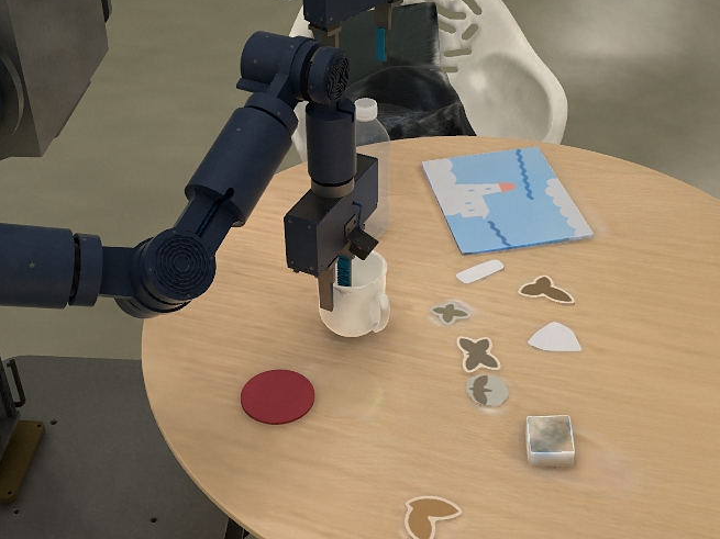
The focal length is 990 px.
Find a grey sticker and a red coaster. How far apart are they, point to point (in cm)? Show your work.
Grey sticker: pixel (484, 391), depth ≈ 122.9 cm
Red coaster: pixel (278, 404), depth ≈ 122.3 cm
Difference in the image plane ≈ 25.6 cm
Depth difference = 122.9 − 122.3 = 0.6 cm
Total distance = √(difference in the image plane² + depth difference²) = √(25.6² + 0.6²) = 25.6 cm
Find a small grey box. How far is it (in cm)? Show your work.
Location: (553, 449)
Edges: (525, 440), (573, 440)
Apparent size = 573 − 525 = 48 px
True size ≈ 5.4 cm
Distance from the camera = focal length × true size / apparent size = 990 × 5.4 / 48 = 111.4 cm
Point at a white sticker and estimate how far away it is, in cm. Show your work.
Location: (554, 341)
Edges: (532, 336), (576, 336)
Apparent size = 576 − 532 = 44 px
True size ≈ 5.7 cm
Distance from the camera = focal length × true size / apparent size = 990 × 5.7 / 44 = 128.2 cm
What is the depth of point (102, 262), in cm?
101.0
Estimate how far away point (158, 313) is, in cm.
102.8
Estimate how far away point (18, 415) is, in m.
1.701
